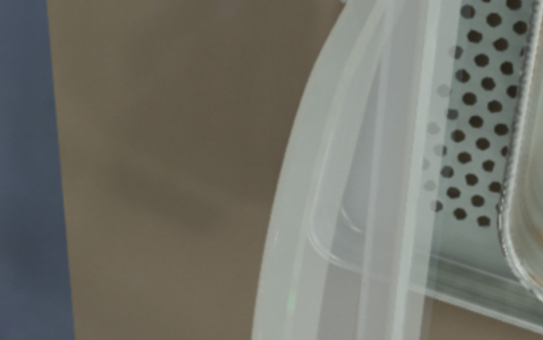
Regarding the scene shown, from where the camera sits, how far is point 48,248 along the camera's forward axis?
1.69 m

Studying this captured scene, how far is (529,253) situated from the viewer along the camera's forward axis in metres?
0.33

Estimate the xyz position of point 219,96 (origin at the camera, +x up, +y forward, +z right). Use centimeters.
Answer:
(2.4, 40.0, -1.7)

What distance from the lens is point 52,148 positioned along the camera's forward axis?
159.5 centimetres

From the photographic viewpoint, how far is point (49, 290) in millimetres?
1732

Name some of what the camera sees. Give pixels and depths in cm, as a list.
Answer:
- container lid [371, 252]: 22.0 cm

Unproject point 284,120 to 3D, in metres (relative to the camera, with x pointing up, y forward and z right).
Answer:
(0.016, 0.397, 0.004)

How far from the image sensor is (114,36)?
0.40 metres

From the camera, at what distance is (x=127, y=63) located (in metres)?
0.41

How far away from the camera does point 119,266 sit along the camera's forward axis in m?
0.45

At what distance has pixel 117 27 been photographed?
398mm
